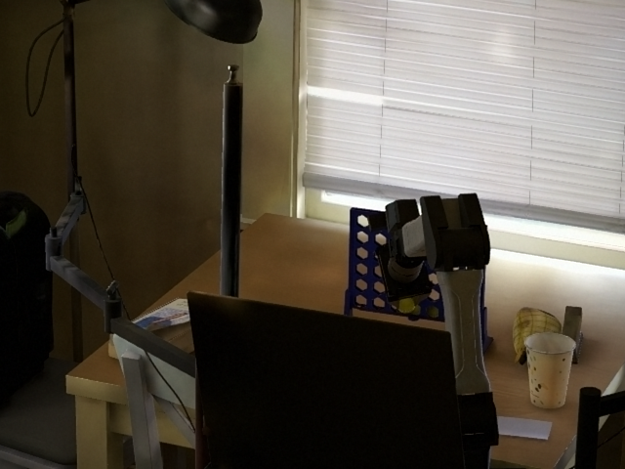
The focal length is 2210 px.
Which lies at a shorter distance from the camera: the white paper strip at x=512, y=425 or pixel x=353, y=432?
pixel x=353, y=432

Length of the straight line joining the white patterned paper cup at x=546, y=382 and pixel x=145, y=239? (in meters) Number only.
1.36

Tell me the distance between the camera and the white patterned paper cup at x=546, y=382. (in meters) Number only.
3.83

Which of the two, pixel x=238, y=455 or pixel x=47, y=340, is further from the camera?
pixel x=47, y=340

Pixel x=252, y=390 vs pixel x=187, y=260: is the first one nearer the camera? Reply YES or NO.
YES

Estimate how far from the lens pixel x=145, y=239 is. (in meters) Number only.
4.92

